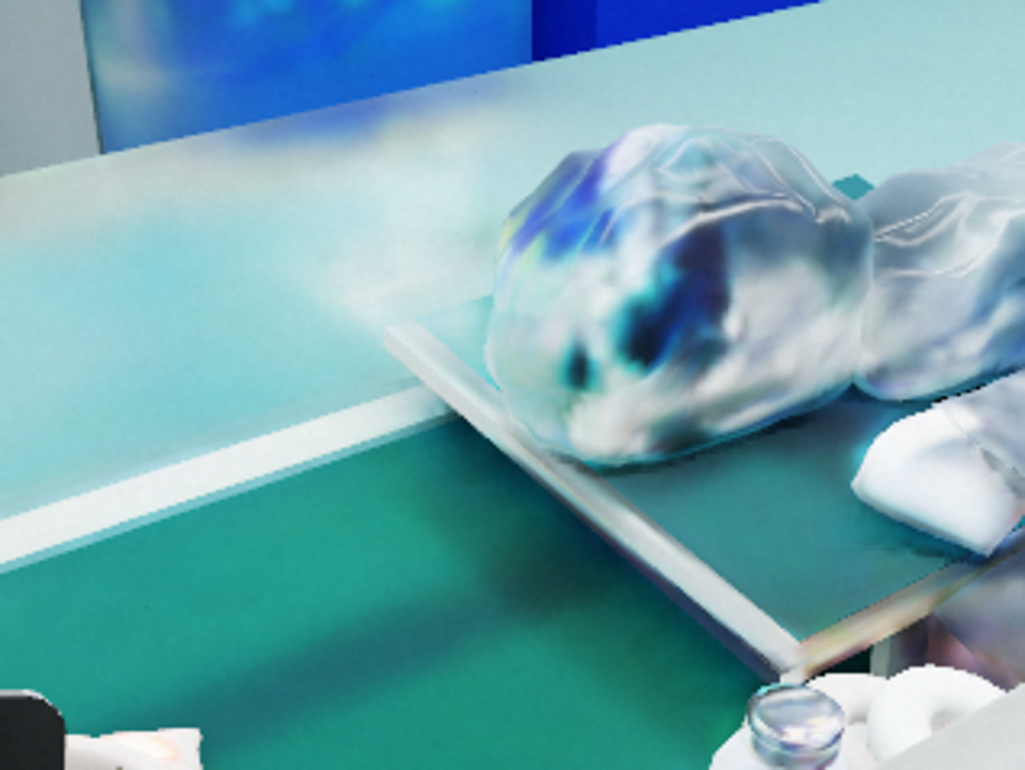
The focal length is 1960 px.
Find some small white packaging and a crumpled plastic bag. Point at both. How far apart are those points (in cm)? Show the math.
Small white packaging: pixel (978, 507), depth ≈ 102.6 cm
Crumpled plastic bag: pixel (762, 327), depth ≈ 107.1 cm
Gap across the image ≈ 15.0 cm
Depth gap = 107.1 - 102.6 = 4.5 cm
Straight-line distance = √(gap across the image² + depth gap²) = √(15.0² + 4.5²) = 15.7 cm
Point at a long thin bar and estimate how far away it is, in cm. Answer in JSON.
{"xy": [591, 497], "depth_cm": 105.7}
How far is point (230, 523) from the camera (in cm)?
114.0
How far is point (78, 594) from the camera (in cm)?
107.2
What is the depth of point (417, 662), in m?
1.035
